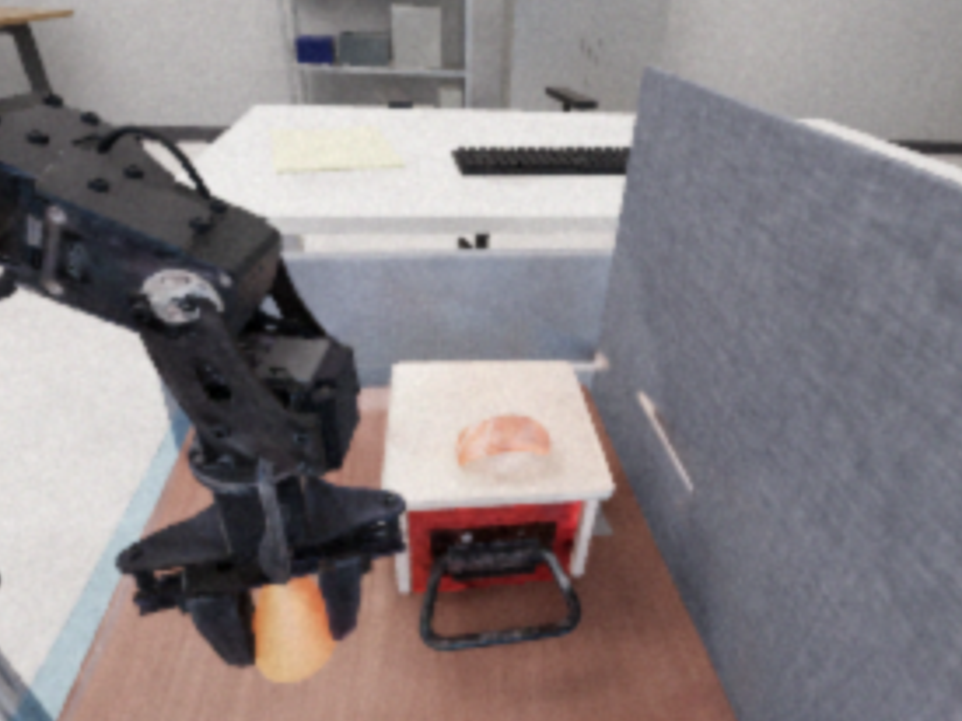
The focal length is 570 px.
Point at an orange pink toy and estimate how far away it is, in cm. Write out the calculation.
Position in the image: (519, 439)
Opposite edges: (454, 448), (549, 440)
Size in pixels = √((549 - 454)² + (448 - 440)²) = 95 px
Actual size ≈ 5.9 cm
Depth = focal length · actual size / size in pixels = 570 · 5.9 / 95 = 35.4 cm
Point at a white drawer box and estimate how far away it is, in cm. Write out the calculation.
Position in the image: (575, 449)
Opposite edges: (381, 479), (604, 457)
Size in pixels = √((604 - 381)² + (479 - 457)²) = 224 px
Actual size ≈ 14.5 cm
Depth = focal length · actual size / size in pixels = 570 · 14.5 / 224 = 36.9 cm
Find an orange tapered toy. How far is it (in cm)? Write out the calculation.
Position in the image: (302, 631)
Opposite edges: (255, 630), (328, 630)
Size in pixels = 328 - 255 = 73 px
Actual size ≈ 2.9 cm
Depth = focal length · actual size / size in pixels = 570 · 2.9 / 73 = 22.6 cm
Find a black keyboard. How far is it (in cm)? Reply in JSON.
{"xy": [585, 162], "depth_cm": 101.0}
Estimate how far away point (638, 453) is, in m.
0.51
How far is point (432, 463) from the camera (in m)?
0.37
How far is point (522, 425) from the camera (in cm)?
36.1
